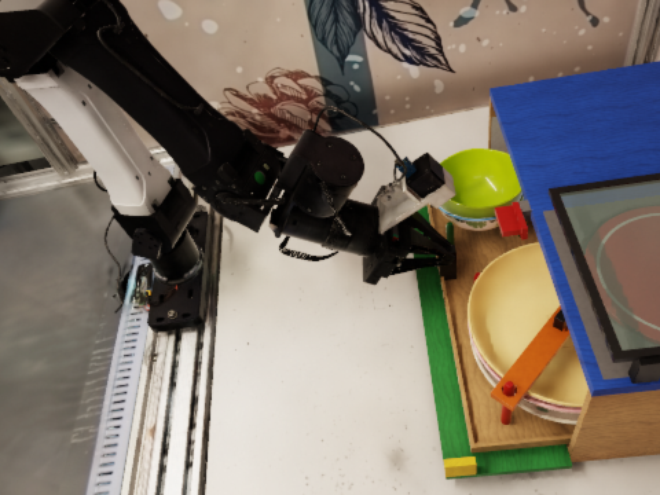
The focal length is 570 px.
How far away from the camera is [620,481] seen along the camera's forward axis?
1.794ft

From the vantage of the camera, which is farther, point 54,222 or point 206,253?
point 54,222

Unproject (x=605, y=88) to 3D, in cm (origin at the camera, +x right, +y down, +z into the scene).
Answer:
(33.1, -19.1, 67.6)

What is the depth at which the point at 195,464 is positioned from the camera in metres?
0.641

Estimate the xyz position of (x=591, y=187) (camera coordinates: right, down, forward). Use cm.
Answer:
(24.9, -5.7, 53.6)

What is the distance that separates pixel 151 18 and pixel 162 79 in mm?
407

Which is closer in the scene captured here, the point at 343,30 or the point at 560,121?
the point at 560,121

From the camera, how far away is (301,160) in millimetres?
536

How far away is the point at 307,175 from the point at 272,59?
0.464 metres

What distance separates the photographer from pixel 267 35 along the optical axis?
90.3 centimetres

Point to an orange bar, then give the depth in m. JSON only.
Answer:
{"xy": [519, 377], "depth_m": 0.529}

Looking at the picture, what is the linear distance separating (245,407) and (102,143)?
336 millimetres

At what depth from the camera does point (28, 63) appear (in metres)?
0.514

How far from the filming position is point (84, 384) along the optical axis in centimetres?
74.5

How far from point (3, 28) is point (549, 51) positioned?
80.9cm

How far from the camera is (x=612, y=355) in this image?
16.80 inches

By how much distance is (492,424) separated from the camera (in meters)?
0.575

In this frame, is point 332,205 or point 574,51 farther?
point 574,51
